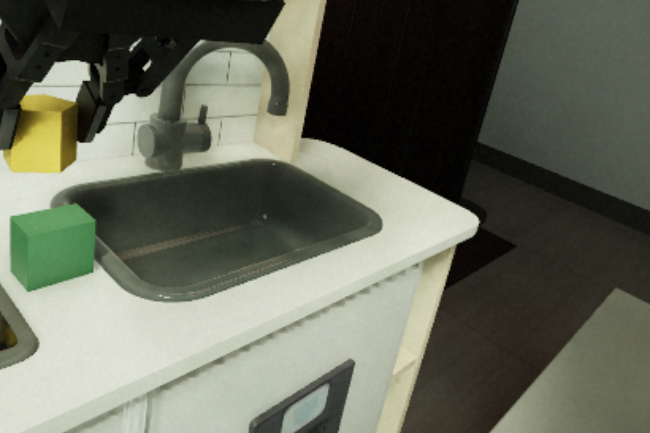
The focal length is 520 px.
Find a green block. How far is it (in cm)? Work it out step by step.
Pixel: (45, 248)
Opposite edges: (45, 209), (60, 282)
Span in pixels = √((60 − 45)² + (282 − 209)²) = 75 px
Physical span ≈ 4.5 cm
Depth = focal length × physical span / span in pixels = 520 × 4.5 / 75 = 31.2 cm
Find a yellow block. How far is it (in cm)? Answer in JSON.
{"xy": [45, 114], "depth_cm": 30.2}
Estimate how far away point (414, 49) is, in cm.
178.9
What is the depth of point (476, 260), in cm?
165.2
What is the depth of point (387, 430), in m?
0.650
